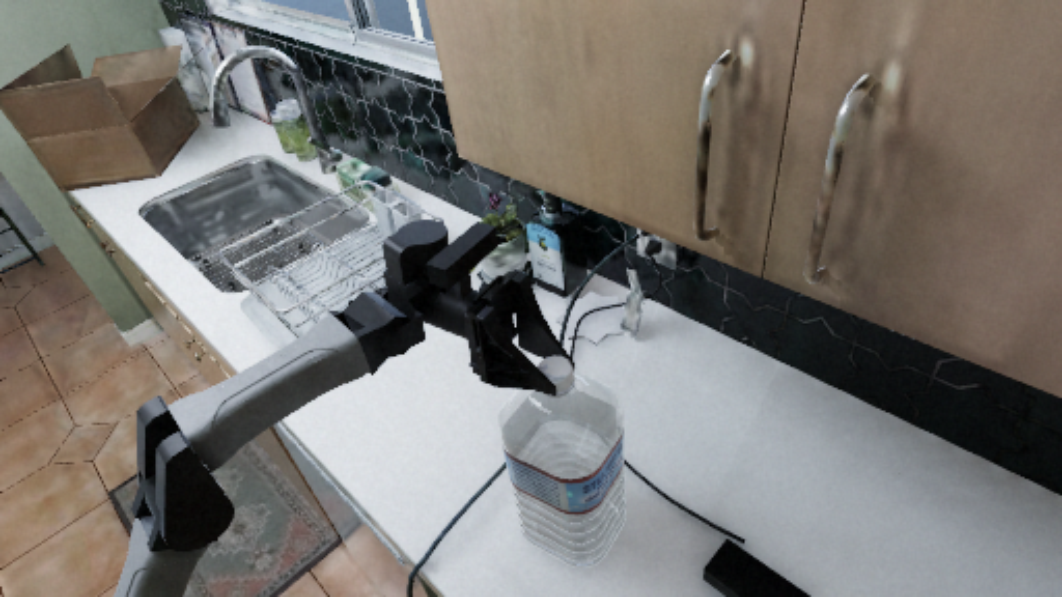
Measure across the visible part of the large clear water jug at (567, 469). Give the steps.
Actual size ≈ 14.3 cm
Endpoints: (508, 471), (623, 468)
Apparent size = sqrt((623 - 508)^2 + (471 - 468)^2) = 115 px
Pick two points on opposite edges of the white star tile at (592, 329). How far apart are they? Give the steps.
Actual size ≈ 8.9 cm
Endpoints: (576, 333), (622, 322)
Apparent size = sqrt((622 - 576)^2 + (333 - 322)^2) = 47 px
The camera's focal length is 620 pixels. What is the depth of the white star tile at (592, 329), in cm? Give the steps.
Depth = focal length * actual size / apparent size = 620 * 8.9 / 47 = 117.4 cm
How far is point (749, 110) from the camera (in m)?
0.49
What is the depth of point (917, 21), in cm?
38.1
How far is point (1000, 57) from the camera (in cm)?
36.2
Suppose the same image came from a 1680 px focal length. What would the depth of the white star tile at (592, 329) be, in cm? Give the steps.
Depth = focal length * actual size / apparent size = 1680 * 8.9 / 47 = 318.1 cm
